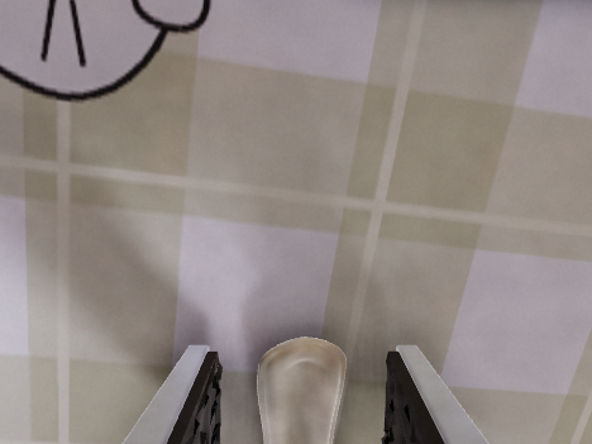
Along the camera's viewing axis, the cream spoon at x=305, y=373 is 99 mm out.
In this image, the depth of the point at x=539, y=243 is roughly 107 mm.
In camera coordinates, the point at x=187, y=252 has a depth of 101 mm.
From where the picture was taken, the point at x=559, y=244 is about 108 mm away.
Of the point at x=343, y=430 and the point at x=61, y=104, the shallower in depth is the point at x=61, y=104.
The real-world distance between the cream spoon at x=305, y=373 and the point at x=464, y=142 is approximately 56 mm.
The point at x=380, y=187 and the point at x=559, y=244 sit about 43 mm from each other.
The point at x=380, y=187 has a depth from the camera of 100 mm.
